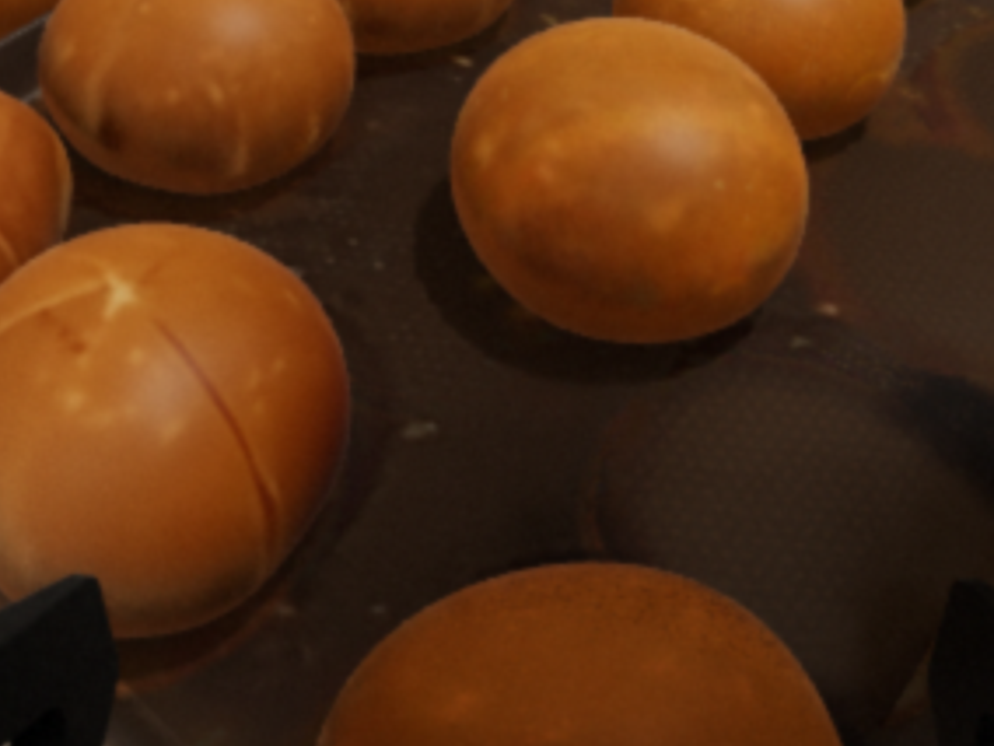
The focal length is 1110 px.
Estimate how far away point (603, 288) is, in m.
0.271
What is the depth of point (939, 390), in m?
0.291
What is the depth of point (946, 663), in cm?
10.6
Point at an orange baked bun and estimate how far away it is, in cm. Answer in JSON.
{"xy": [565, 183], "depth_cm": 26.9}
